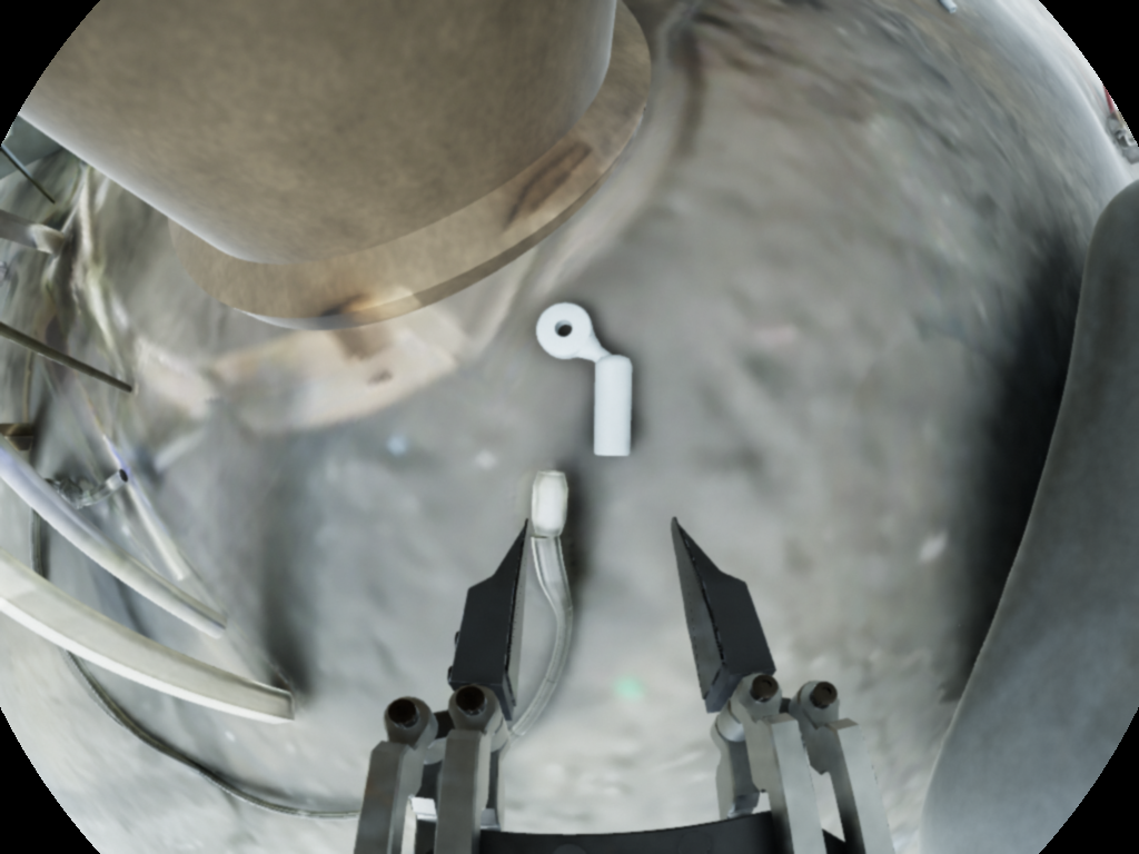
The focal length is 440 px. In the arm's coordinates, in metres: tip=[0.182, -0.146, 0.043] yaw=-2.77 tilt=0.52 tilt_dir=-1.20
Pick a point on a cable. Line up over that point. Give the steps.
Cable: at (551, 569)
Going straight down, the gripper lands at: (593, 499)
Error right in the image ≈ -0.016 m
Error up in the image ≈ -0.026 m
Image right, in the arm's axes = (cos(yaw), sin(yaw)) = (cos(-2.77), sin(-2.77)) = (-0.932, -0.363)
Image up, in the arm's axes = (-sin(yaw), cos(yaw)) = (0.363, -0.932)
Move = error right * image right + error up * image up = -0.016 * (-0.932, -0.363) + (-0.026) * (0.363, -0.932) = (0.005, 0.030) m
New position = tip + move = (0.182, -0.146) + (0.005, 0.030) = (0.187, -0.116) m
Distance to move = sqrt(0.005^2 + 0.030^2) = 0.030 m
Lined up before the move (within 0.02 m)? 0.030 >= 0.02, so no
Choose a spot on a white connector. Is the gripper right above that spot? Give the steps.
White connector: at (613, 407)
Going straight down, the gripper lands at: (593, 499)
Error right in the image ≈ 0.007 m
Error up in the image ≈ 0.038 m
Image right, in the arm's axes = (cos(yaw), sin(yaw)) = (cos(-2.77), sin(-2.77)) = (-0.932, -0.363)
Image up, in the arm's axes = (-sin(yaw), cos(yaw)) = (0.363, -0.932)
Move = error right * image right + error up * image up = 0.007 * (-0.932, -0.363) + 0.038 * (0.363, -0.932) = (0.007, -0.038) m
New position = tip + move = (0.182, -0.146) + (0.007, -0.038) = (0.189, -0.184) m
Distance to move = sqrt(0.007^2 + (-0.038)^2) = 0.039 m
Lined up (within 0.02 m)? 0.039 >= 0.02, so no
